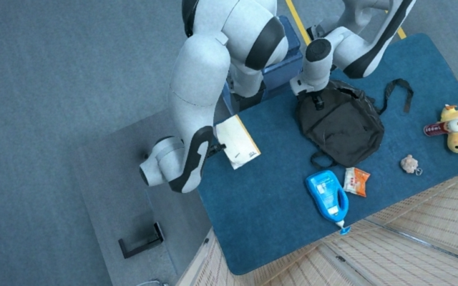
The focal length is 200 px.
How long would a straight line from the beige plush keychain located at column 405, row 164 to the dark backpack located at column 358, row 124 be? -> 273 mm
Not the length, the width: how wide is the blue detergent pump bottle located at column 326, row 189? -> 133 mm
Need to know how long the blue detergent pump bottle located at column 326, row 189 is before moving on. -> 234 mm
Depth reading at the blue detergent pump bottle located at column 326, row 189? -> 914 mm
